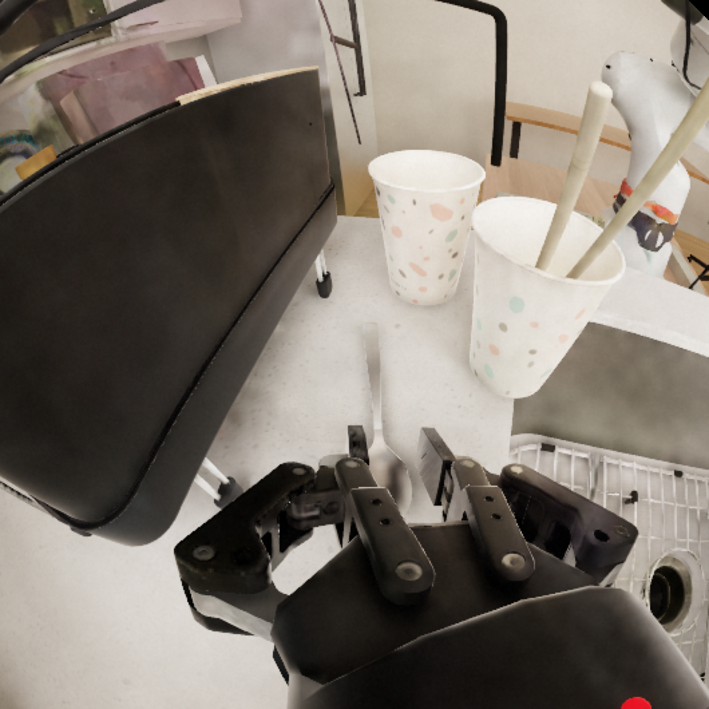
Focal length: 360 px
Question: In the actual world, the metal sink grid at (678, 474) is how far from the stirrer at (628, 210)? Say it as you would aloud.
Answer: Five hundred thirty-one millimetres

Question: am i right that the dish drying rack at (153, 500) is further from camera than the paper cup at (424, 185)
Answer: No

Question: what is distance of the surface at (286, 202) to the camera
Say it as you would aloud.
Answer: One hundred ninety-three millimetres

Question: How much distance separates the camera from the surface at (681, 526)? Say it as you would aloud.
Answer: Three hundred twenty-six millimetres

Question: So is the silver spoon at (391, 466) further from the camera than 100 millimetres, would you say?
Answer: Yes

